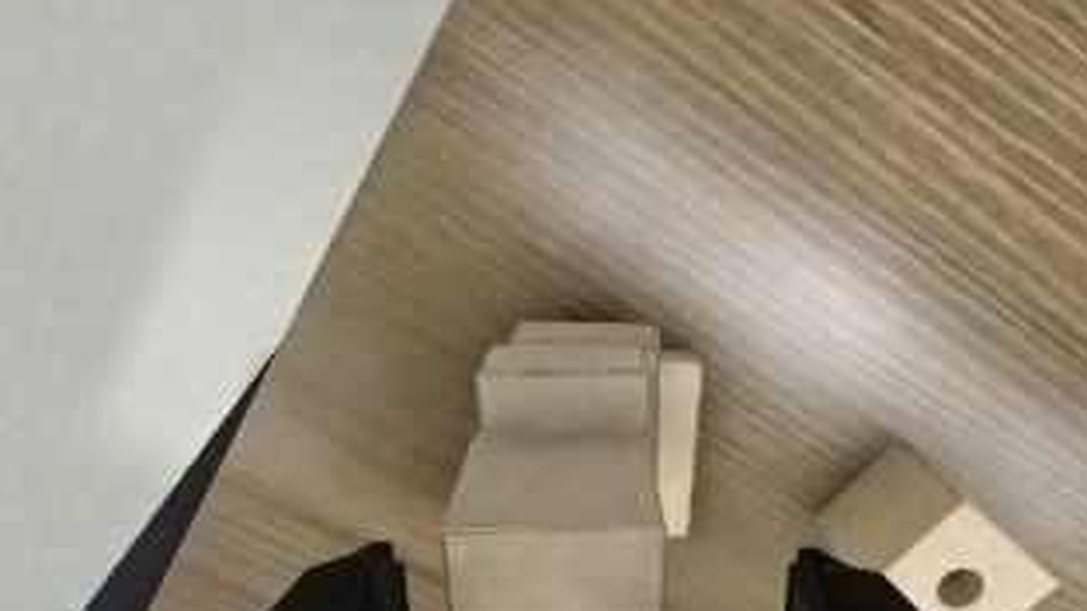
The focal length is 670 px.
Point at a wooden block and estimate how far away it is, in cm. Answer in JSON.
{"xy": [588, 380], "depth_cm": 11.0}
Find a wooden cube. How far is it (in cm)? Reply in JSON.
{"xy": [540, 519], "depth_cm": 8.7}
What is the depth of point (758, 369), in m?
0.153
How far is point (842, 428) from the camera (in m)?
0.158
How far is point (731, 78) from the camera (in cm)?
13.4
